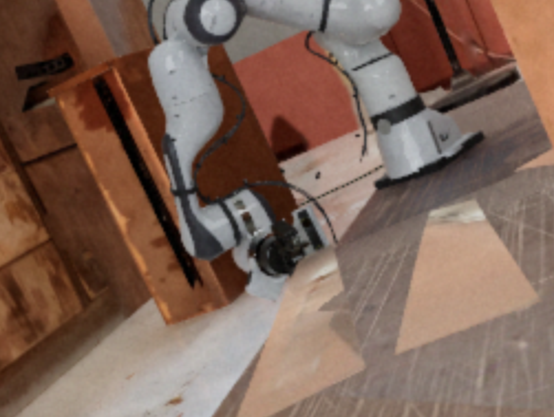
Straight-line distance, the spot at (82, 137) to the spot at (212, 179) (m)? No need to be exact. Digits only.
0.3

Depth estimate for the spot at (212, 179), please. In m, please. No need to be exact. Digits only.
2.4

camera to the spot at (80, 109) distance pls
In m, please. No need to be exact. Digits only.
2.3

